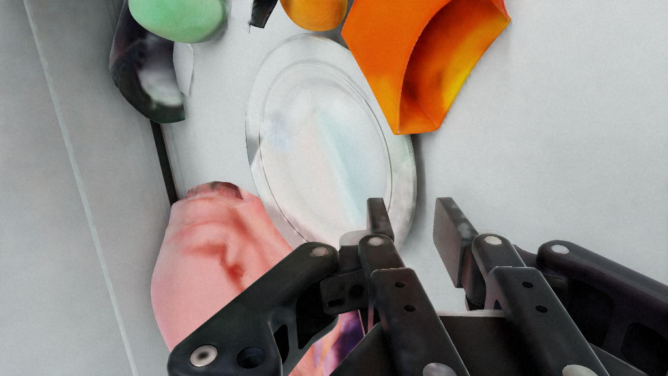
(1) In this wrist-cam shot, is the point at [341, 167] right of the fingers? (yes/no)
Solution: no
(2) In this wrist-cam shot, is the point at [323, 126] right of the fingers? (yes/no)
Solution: no
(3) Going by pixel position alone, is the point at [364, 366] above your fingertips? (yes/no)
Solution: no
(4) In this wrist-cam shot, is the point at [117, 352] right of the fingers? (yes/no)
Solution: no
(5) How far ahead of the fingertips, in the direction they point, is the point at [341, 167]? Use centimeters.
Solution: 9
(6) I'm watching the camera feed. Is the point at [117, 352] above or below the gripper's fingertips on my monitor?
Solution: below
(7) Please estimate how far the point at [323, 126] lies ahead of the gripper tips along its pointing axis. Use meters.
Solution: 0.10
